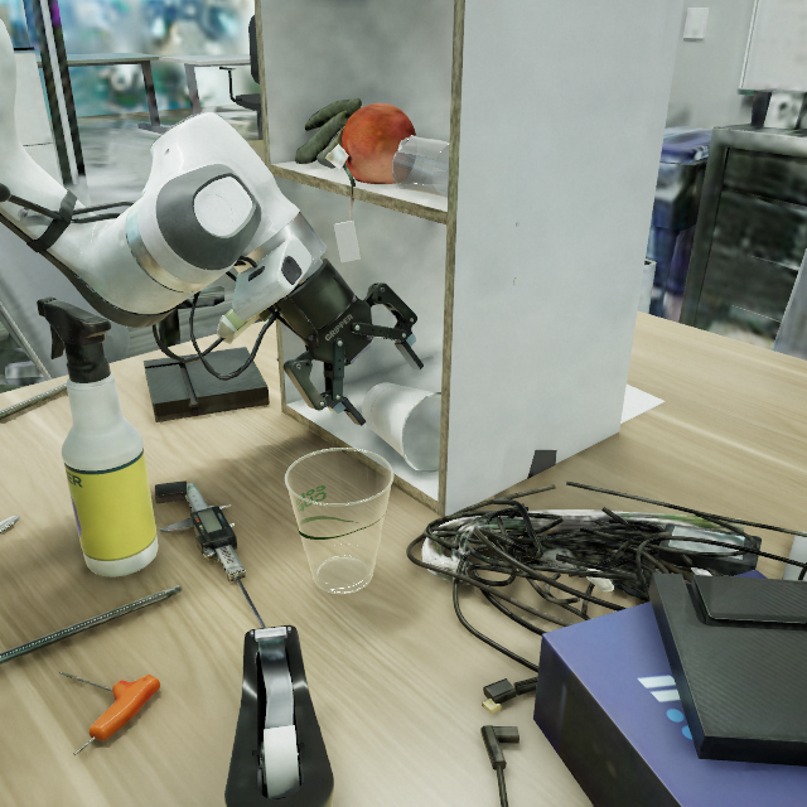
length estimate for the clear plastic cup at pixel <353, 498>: 0.13 m
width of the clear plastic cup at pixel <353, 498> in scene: 0.08 m
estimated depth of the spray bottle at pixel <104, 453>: 0.68 m
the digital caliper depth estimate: 0.76 m
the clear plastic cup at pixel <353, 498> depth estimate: 0.74 m
